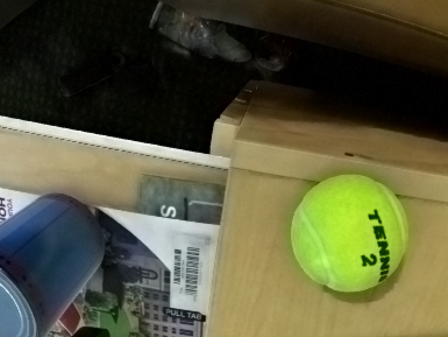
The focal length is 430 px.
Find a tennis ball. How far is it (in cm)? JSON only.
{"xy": [346, 210], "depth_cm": 21.0}
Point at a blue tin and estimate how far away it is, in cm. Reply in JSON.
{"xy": [16, 257], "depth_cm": 20.1}
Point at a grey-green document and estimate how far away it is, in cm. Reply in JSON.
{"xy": [187, 204], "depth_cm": 29.9}
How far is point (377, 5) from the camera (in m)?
0.28
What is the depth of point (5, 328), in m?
0.20
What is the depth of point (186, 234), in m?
0.30
